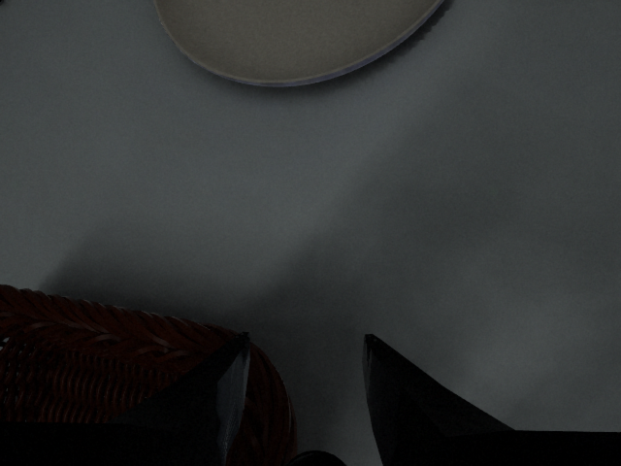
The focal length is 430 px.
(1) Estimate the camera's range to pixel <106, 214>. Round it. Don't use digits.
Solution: Twenty-eight centimetres.
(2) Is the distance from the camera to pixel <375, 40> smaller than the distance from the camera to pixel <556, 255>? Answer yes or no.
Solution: No.
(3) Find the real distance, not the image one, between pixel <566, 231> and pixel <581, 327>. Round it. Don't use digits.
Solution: Five centimetres.
